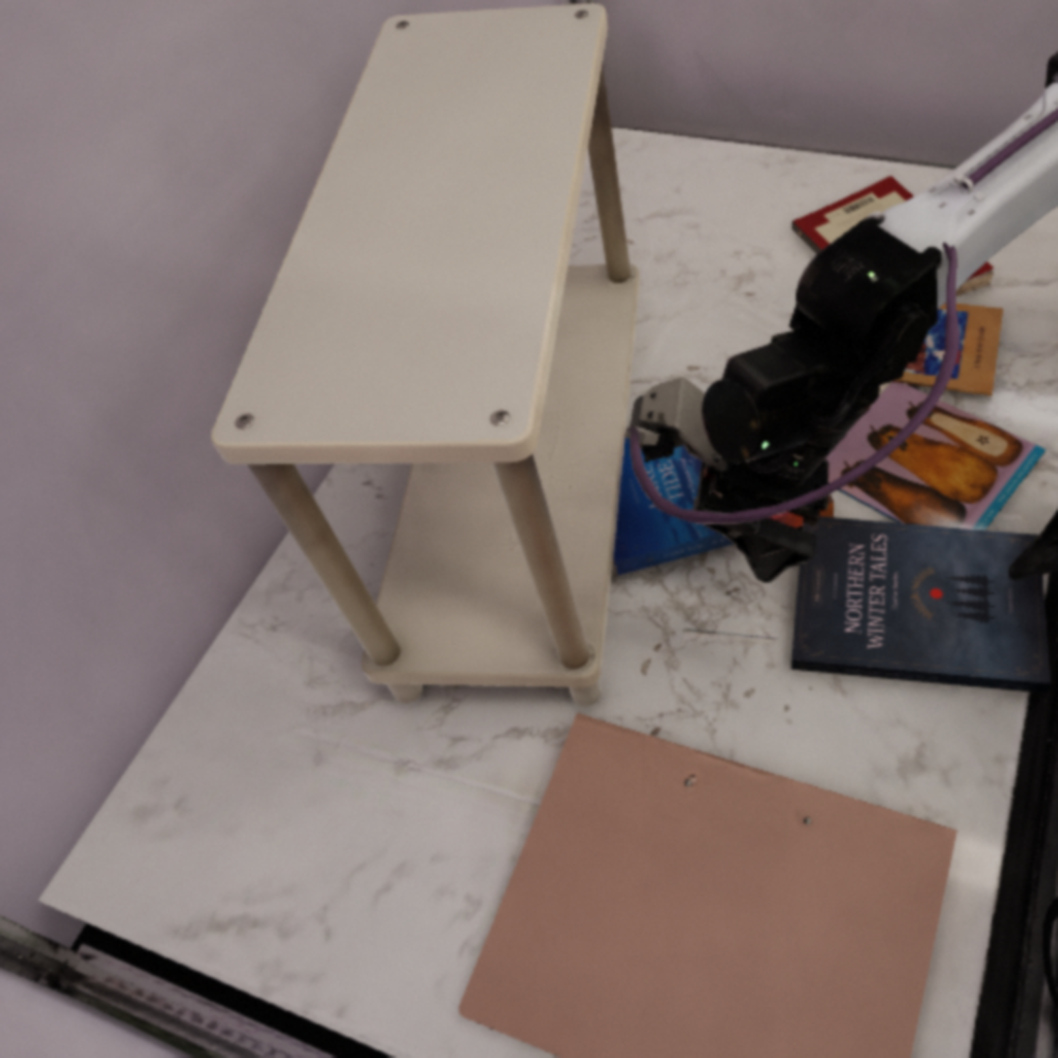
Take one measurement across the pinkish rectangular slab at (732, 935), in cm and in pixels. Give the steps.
Actual size ≈ 30.6 cm
Endpoints: (515, 868), (923, 994)
Size in pixels = √((923 - 515)² + (994 - 868)²) = 427 px
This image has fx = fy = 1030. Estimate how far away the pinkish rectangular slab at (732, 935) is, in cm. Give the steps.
Distance = focal length × actual size / size in pixels = 1030 × 30.6 / 427 = 73.8 cm
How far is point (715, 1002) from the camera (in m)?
0.719
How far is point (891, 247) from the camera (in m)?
0.659
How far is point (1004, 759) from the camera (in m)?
0.811
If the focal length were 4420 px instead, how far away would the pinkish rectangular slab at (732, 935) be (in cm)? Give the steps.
Distance = focal length × actual size / size in pixels = 4420 × 30.6 / 427 = 316.7 cm
